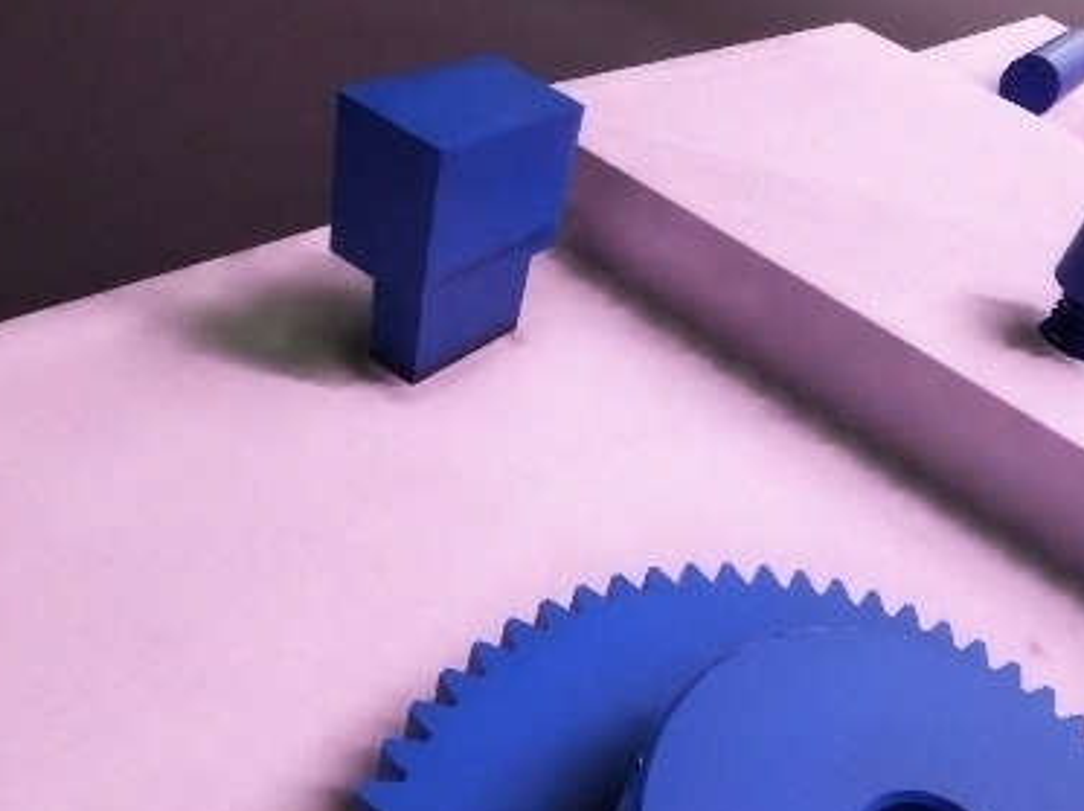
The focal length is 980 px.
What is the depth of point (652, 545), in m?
0.09
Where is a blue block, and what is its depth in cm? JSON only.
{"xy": [480, 132], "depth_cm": 8.5}
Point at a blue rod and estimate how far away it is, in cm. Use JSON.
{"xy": [1030, 79], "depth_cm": 22.6}
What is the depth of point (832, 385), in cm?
11.5
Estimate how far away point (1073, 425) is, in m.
0.10
